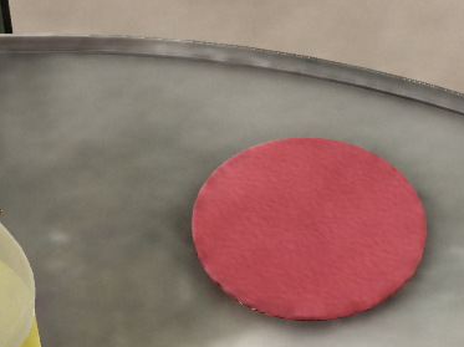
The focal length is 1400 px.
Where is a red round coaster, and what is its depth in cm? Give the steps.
Pixel: (310, 208)
Opposite edges: (191, 228), (426, 228)
Apparent size = 426 - 191 = 235 px
Actual size: about 8.8 cm
Distance = focal length * actual size / apparent size = 1400 * 8.8 / 235 = 52.4 cm
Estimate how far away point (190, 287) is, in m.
0.51
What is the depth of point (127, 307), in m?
0.50
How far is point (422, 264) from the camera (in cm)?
52.5
